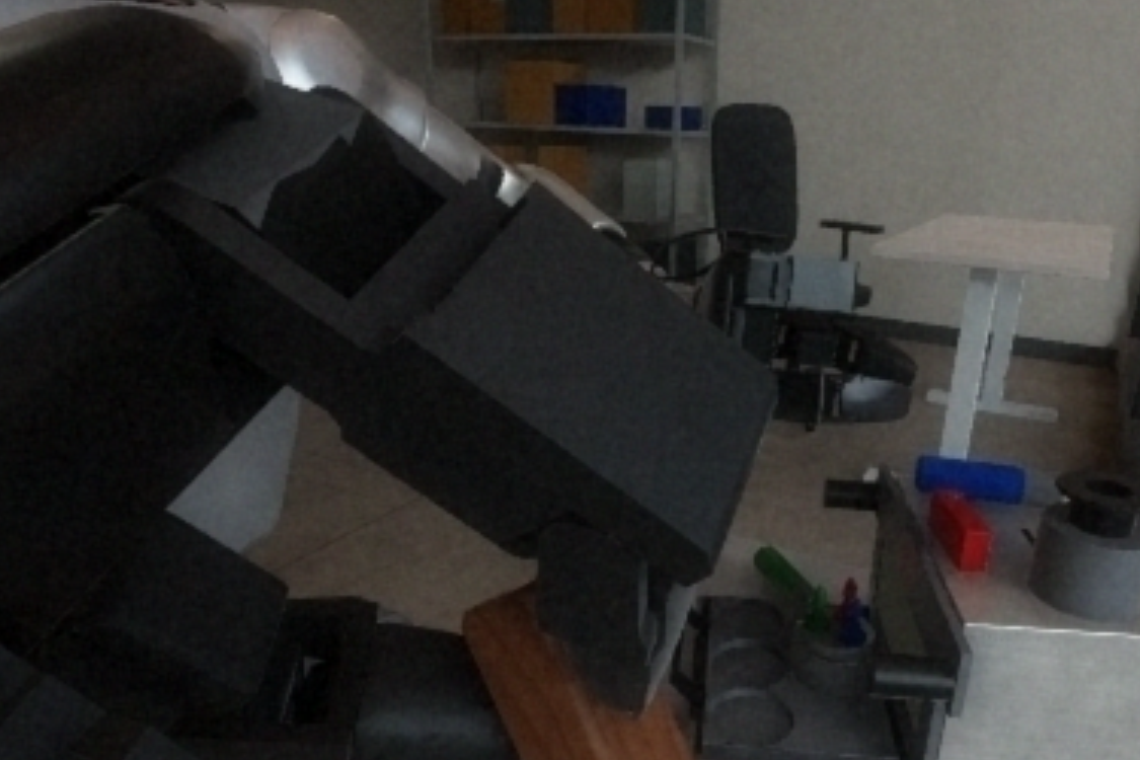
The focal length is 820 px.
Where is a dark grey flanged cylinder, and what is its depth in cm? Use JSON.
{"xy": [1086, 533], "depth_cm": 34.4}
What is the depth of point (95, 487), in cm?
6.8
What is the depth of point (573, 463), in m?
0.074
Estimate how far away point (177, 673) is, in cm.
10.9
